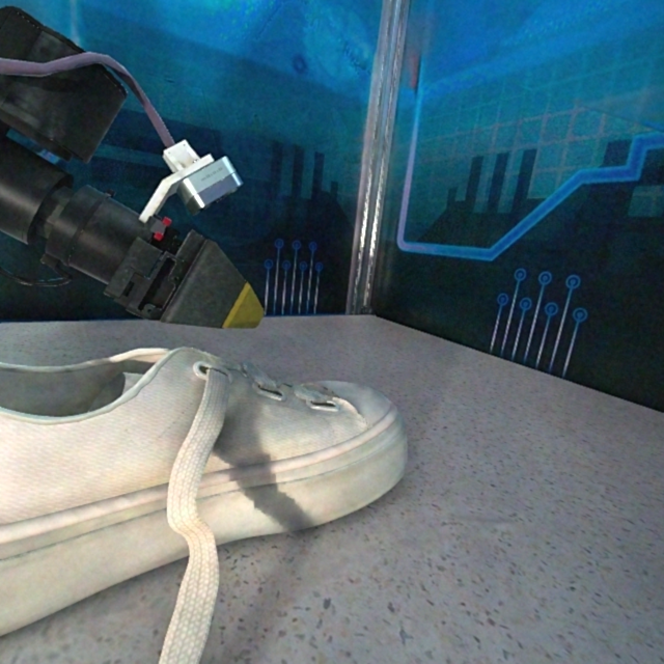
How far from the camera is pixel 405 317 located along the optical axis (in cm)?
76.8

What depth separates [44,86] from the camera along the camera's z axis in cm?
24.0

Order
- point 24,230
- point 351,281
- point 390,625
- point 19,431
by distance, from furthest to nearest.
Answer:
point 351,281 > point 24,230 > point 390,625 > point 19,431

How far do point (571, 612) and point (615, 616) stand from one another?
1.9 cm

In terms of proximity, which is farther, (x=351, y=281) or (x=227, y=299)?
(x=351, y=281)

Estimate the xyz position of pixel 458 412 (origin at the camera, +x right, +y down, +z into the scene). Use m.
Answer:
(0.118, 0.075, 0.369)

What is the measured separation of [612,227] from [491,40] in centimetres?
34.7

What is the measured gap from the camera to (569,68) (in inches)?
19.72

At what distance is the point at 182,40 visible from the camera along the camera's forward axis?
572mm

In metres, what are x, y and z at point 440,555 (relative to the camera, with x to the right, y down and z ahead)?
(0.053, 0.109, 0.193)

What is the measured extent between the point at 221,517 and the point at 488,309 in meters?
0.538

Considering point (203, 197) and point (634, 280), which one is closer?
point (203, 197)

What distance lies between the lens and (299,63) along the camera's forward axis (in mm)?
669

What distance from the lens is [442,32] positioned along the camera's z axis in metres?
0.665

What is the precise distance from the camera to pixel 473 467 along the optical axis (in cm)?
27.6

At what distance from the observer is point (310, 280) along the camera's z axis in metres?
0.794

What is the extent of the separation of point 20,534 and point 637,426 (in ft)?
1.537
